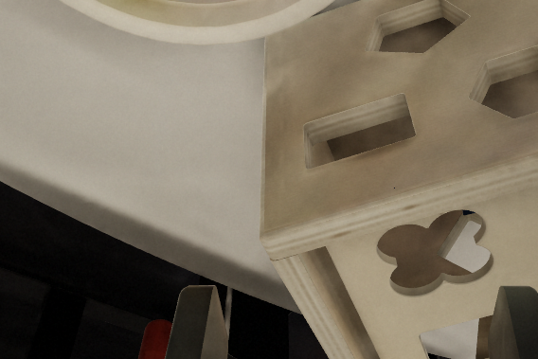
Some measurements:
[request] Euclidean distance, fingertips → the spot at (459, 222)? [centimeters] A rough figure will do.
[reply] 24cm
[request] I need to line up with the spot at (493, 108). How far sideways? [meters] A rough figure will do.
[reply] right by 0.07m
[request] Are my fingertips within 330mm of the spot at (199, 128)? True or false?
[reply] true
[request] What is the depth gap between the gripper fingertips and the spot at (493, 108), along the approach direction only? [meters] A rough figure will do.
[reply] 0.19m
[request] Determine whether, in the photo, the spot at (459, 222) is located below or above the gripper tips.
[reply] above
